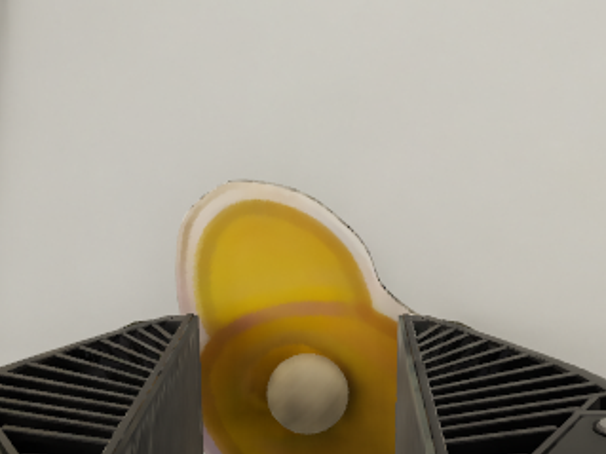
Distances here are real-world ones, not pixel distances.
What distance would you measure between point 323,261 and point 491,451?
68 mm

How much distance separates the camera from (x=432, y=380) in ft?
0.375

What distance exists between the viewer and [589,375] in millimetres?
115

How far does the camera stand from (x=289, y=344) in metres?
0.164

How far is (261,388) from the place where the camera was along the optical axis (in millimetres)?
165

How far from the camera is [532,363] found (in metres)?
0.123

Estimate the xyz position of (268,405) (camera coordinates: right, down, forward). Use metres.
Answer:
(-0.005, 0.029, 0.160)

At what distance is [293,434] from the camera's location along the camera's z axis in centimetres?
16.7

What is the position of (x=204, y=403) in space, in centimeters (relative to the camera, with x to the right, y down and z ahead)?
(-1.7, 3.0, 16.6)

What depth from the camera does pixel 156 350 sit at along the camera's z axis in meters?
0.127

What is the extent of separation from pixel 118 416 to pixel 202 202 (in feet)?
0.201

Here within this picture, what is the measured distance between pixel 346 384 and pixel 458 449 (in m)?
0.064

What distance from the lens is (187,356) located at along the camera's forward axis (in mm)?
134

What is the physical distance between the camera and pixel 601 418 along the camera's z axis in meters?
0.102

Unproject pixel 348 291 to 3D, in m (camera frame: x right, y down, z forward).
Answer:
(0.008, 0.011, 0.162)
